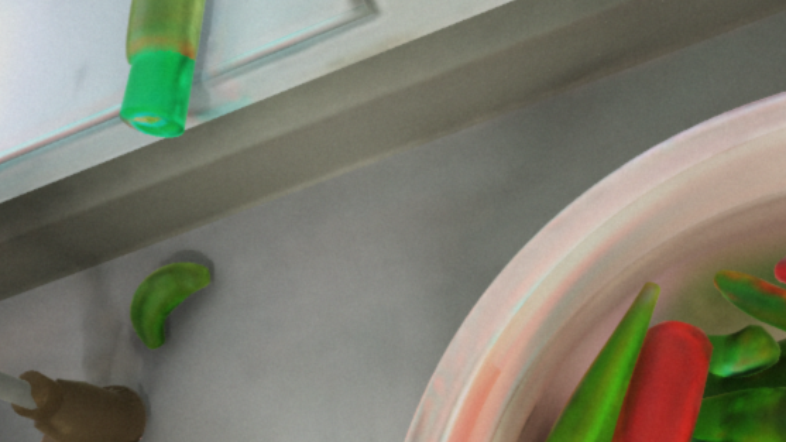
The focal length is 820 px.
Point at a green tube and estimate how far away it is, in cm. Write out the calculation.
Location: (151, 30)
Opposite edges: (127, 28), (201, 28)
Apparent size = 201 - 127 = 74 px
Real size ≈ 2.6 cm
Distance = focal length · real size / apparent size = 820 · 2.6 / 74 = 28.8 cm
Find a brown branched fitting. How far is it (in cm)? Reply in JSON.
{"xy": [120, 417], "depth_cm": 34.5}
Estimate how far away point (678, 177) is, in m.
0.22
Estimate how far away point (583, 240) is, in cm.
22.0
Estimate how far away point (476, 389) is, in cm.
22.4
